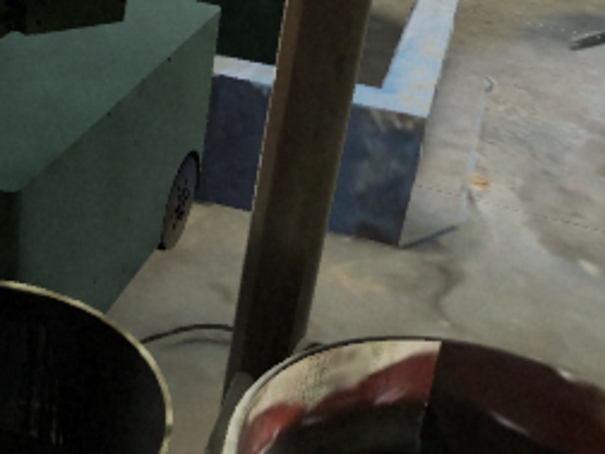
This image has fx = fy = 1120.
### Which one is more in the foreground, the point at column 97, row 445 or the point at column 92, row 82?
The point at column 97, row 445.

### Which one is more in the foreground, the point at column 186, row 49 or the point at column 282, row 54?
The point at column 282, row 54.

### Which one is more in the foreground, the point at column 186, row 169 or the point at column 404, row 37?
The point at column 186, row 169.

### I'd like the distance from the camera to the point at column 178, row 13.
1.35 metres.

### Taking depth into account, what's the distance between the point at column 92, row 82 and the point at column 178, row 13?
0.26 metres.

